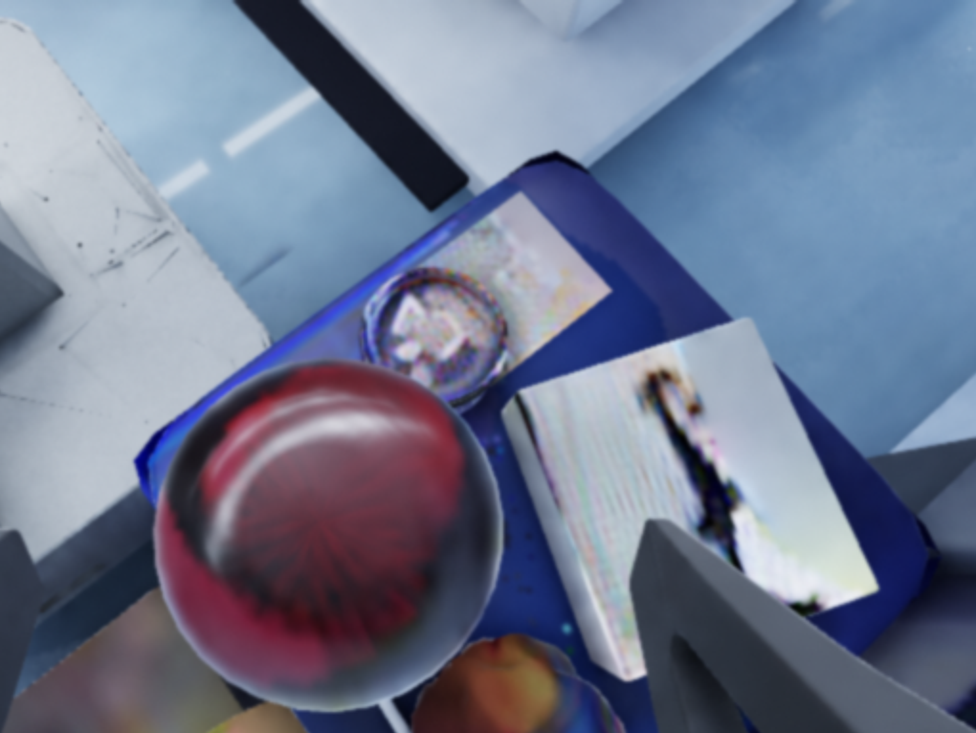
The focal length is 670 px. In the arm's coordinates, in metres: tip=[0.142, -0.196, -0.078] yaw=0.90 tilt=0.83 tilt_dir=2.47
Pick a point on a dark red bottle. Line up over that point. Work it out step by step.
Dark red bottle: at (339, 519)
Where the gripper would land: (341, 552)
Offset right in the picture ≈ 0.001 m
Offset up in the picture ≈ 0.006 m
Picture right, in the arm's axes = (cos(yaw), sin(yaw)) = (cos(0.90), sin(0.90)) = (0.622, 0.783)
Picture up, in the arm's axes = (-sin(yaw), cos(yaw)) = (-0.783, 0.622)
Move = offset right * picture right + offset up * picture up = 0.001 * (0.622, 0.783) + 0.006 * (-0.783, 0.622) = (-0.004, 0.005) m
Goal = tip + move = (0.142, -0.196) + (-0.004, 0.005) = (0.138, -0.191) m
Distance to move = sqrt((-0.004)^2 + 0.005^2) = 0.006 m
Lined up before moving (within 0.02 m)? 0.006 < 0.02, so yes
